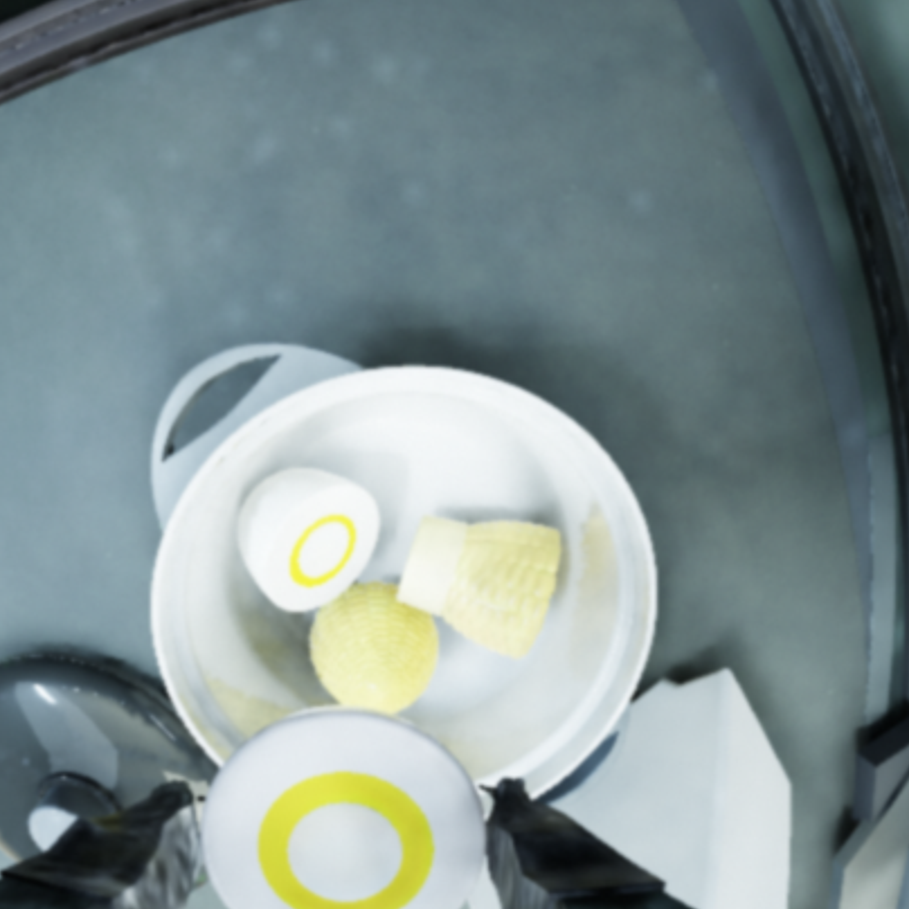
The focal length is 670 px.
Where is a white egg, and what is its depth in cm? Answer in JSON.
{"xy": [280, 541], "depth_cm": 15.8}
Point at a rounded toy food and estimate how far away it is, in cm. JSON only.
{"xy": [343, 858], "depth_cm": 7.3}
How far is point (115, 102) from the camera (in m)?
0.192
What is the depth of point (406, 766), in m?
0.078
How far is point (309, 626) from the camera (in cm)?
19.6
